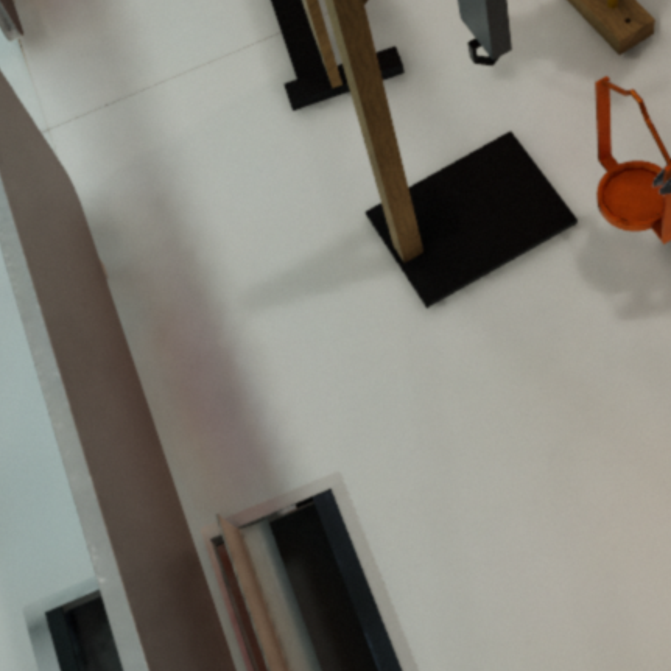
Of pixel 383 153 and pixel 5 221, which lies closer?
pixel 5 221

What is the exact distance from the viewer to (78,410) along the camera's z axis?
920mm

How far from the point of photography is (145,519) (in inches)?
39.37

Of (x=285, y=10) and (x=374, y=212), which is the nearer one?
(x=374, y=212)

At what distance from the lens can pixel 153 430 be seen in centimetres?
121.6

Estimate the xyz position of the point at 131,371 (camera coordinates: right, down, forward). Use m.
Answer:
(-0.192, 0.034, 1.233)

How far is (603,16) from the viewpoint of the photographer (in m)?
1.342

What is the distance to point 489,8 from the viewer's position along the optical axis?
3.254ft

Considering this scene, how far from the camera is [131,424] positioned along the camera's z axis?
1.113 meters

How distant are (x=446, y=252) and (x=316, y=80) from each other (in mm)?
251

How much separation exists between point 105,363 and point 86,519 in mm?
266

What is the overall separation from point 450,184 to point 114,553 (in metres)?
0.601

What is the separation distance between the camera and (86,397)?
96.6cm

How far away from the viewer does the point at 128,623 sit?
2.708ft

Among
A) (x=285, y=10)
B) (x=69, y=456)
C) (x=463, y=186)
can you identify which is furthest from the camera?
(x=285, y=10)

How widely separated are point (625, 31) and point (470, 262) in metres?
0.297

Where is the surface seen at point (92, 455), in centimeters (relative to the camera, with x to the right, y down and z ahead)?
(-16.7, 8.3, 90.5)

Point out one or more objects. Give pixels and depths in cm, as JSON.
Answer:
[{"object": "gallows", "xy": [500, 189], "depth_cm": 129.4}, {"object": "orange holder", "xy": [626, 190], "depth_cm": 116.4}, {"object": "peg block", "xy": [639, 24], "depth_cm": 133.1}]
